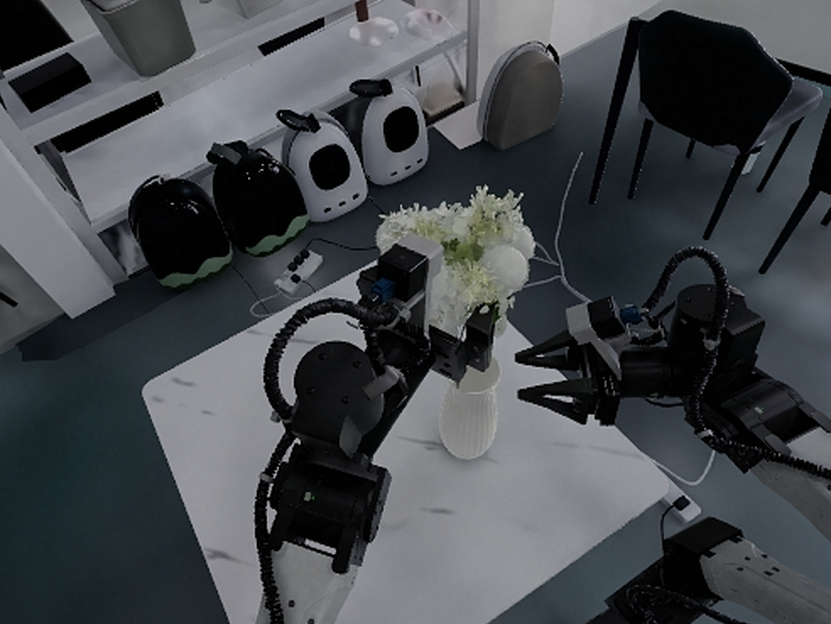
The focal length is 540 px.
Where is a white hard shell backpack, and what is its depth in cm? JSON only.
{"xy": [336, 190], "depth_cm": 234.5}
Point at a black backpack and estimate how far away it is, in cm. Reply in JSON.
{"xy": [166, 215], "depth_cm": 208.4}
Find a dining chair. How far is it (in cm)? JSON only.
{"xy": [700, 68], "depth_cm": 156.8}
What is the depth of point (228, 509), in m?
0.941
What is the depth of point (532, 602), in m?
1.441
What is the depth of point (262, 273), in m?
2.336
